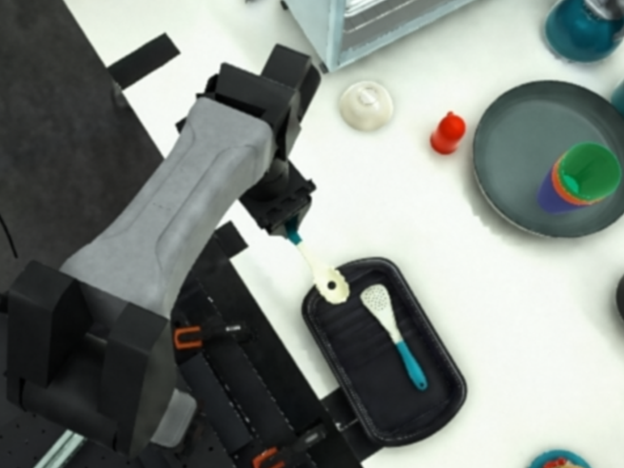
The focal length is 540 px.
What is the depth value of the black tray at (350,328), in inches? Round it. Say it as you would aloud. Answer: thirty inches
Report the point-to-point distance between the green cup at (591,176) and the black tray at (350,328). Answer in inches. Round it. Say it as you would aloud. Answer: sixteen inches
Could you work out the distance between the spot at pixel (317,408) and the pasta spoon at (321,279), in inches? Round it. Say it as you would aloud. Answer: thirty-five inches
What's the distance between the spot at pixel (265,359) and the spot at pixel (203,261), in inches? Round it. Say it as you would aloud. Answer: thirteen inches
checking depth order, the spot at pixel (317,408) or the pasta spoon at (321,279) nearer the camera? Answer: the pasta spoon at (321,279)
